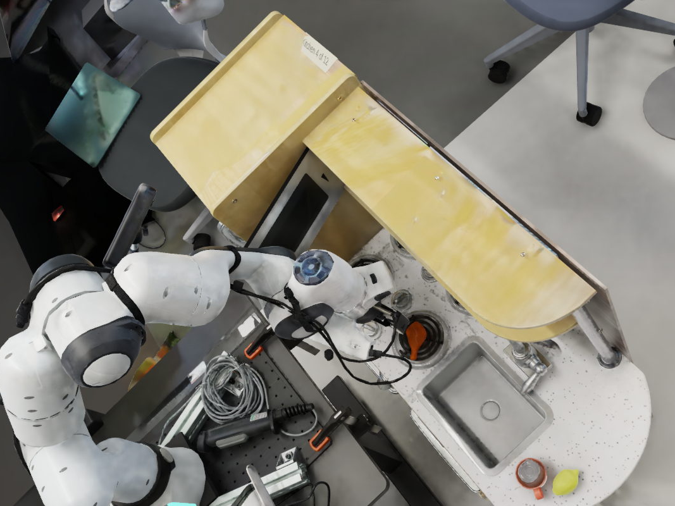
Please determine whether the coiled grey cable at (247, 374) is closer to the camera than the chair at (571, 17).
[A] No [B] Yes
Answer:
[B]
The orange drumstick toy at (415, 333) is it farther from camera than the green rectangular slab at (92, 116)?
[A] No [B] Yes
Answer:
[A]
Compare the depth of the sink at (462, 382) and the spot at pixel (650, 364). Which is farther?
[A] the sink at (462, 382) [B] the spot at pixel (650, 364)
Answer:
[B]
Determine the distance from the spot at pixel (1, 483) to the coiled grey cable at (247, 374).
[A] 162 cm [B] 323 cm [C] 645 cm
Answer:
[A]
